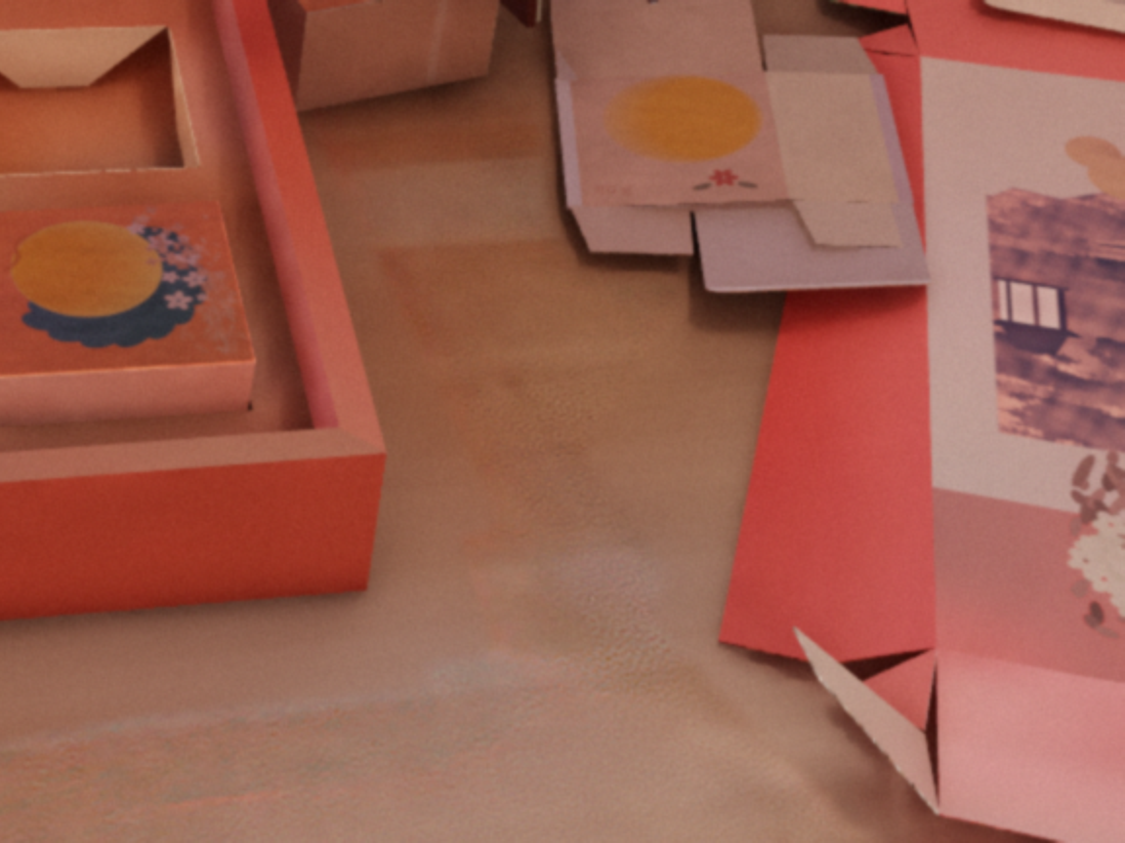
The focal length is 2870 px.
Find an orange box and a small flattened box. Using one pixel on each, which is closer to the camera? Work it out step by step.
Orange box: at (47, 295), depth ≈ 94.0 cm
Small flattened box: at (668, 100), depth ≈ 112.3 cm
Depths: 94.0 < 112.3
Closer: orange box
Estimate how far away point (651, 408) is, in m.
1.009
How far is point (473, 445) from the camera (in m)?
0.987
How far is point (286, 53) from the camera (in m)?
1.105
